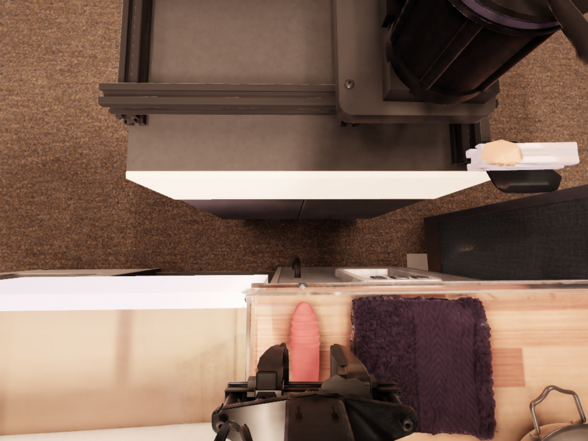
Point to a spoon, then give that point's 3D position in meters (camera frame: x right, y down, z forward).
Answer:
[303, 334], at (0.007, 0.087, 0.202)

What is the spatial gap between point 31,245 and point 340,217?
2.782ft

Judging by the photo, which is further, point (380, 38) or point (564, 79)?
point (564, 79)

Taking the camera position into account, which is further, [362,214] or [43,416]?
[362,214]

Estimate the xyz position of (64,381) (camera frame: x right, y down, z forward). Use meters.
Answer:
(-0.256, 0.180, 0.295)

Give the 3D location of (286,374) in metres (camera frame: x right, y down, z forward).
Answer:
(-0.004, 0.092, 0.159)

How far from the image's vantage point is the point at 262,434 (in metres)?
0.128

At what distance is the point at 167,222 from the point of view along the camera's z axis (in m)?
0.746

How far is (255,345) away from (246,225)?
554mm

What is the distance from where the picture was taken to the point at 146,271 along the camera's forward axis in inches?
25.89

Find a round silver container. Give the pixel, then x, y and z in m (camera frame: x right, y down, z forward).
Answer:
(579, 433), at (0.218, 0.163, 0.202)

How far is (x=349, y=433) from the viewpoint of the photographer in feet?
0.347

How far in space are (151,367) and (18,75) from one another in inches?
39.48

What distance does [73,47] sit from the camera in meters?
0.793

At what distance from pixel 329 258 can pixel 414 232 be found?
10.06 inches

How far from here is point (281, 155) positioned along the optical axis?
0.274 m

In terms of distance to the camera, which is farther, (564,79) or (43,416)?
(564,79)

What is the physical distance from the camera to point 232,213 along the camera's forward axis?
0.563m

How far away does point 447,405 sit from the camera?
0.205 meters
